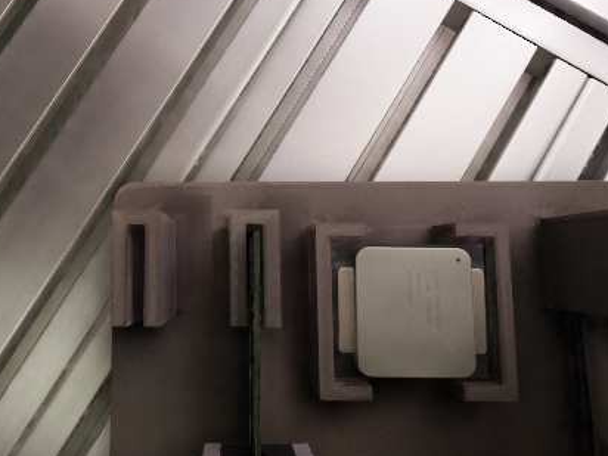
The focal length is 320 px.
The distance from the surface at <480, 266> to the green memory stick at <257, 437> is 92 millimeters.
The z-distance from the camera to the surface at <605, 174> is 161 millimeters.
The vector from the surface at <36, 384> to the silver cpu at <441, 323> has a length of 149 millimeters.
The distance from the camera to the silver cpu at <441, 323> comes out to 114 millimeters.
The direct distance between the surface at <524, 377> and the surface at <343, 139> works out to 111 millimeters.
